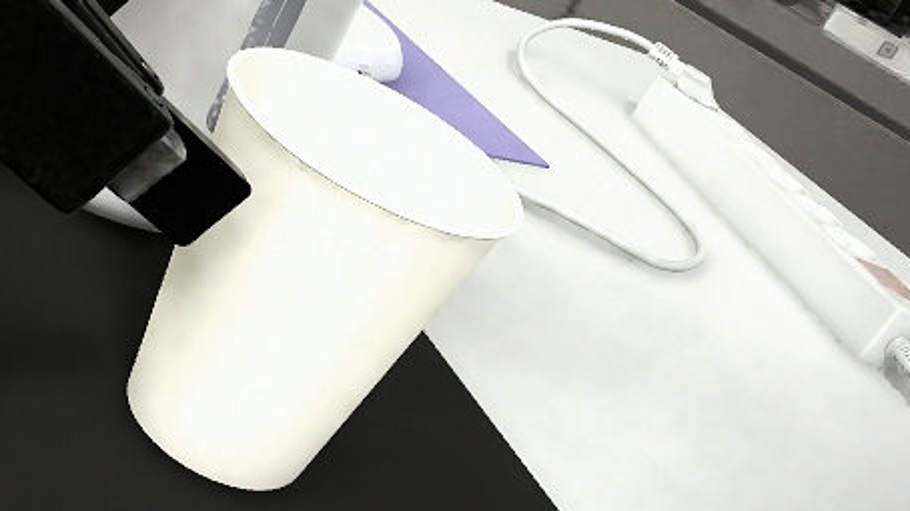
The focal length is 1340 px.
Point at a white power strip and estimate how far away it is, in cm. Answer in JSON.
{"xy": [874, 293], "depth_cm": 80.1}
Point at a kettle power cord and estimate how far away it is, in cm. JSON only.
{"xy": [614, 237], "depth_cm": 75.1}
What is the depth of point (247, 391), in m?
0.37
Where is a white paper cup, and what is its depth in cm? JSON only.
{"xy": [325, 213], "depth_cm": 33.4}
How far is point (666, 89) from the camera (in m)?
1.03
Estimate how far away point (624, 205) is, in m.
0.85
